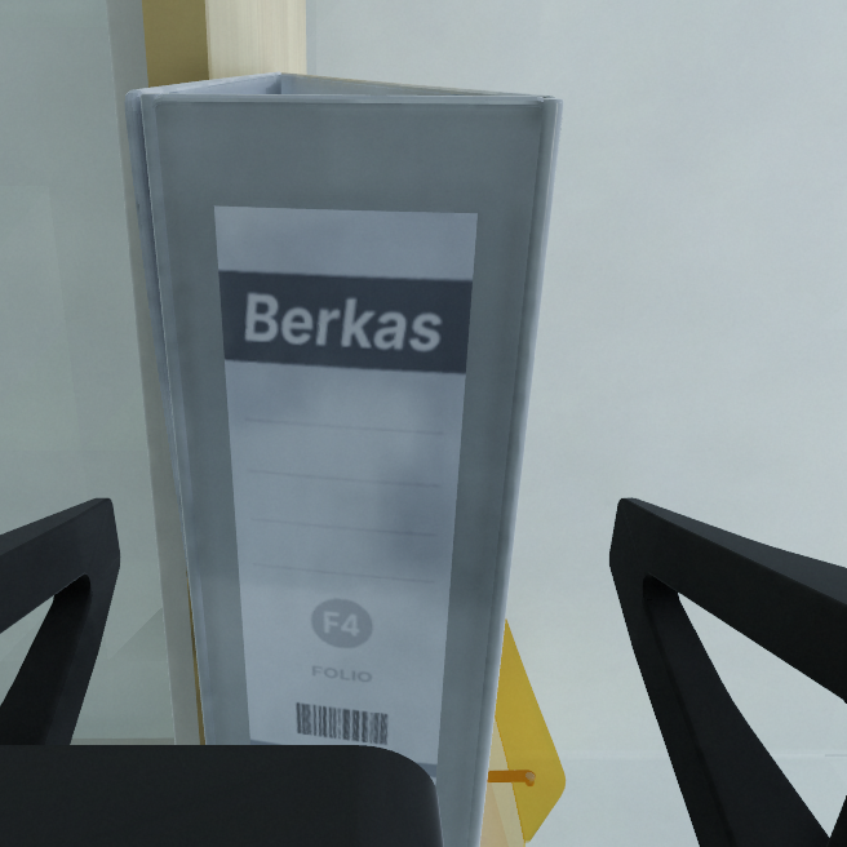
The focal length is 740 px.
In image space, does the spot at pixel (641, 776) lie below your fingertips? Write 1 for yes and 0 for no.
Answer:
1
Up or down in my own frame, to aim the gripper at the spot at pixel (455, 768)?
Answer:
down
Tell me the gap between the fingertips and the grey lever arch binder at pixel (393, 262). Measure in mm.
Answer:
48
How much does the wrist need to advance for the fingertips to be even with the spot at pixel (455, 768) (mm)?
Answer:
16
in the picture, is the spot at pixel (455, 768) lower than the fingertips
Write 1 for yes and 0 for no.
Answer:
1
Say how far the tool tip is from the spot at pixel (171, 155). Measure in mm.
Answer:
75
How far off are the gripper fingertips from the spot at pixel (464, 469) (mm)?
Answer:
26
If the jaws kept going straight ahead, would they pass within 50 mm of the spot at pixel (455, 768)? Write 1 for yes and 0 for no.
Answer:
0
